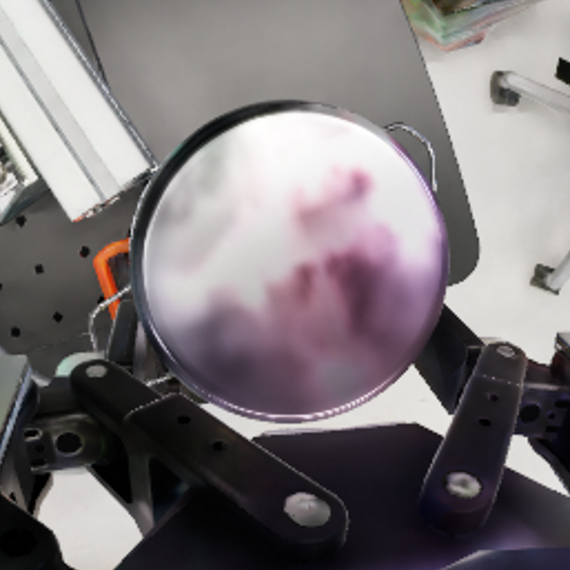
[INFO] the surface at (389, 242) depth estimate: 0.137 m.
[INFO] the metal pot seen at (256, 260) depth estimate: 0.131 m.
[INFO] the surface at (329, 347) depth estimate: 0.137 m.
[INFO] the surface at (112, 528) depth estimate: 1.038 m.
